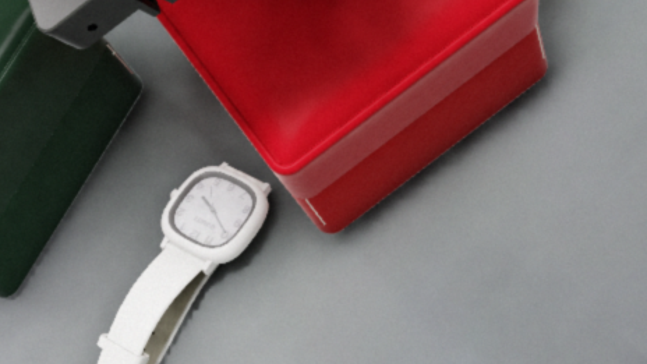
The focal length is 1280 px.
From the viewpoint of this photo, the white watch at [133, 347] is 43 cm away.
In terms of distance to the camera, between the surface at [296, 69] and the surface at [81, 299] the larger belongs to the surface at [81, 299].
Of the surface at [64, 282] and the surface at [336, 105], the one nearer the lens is the surface at [336, 105].
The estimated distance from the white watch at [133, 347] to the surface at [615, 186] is 17 cm.
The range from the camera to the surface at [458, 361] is 42 cm.
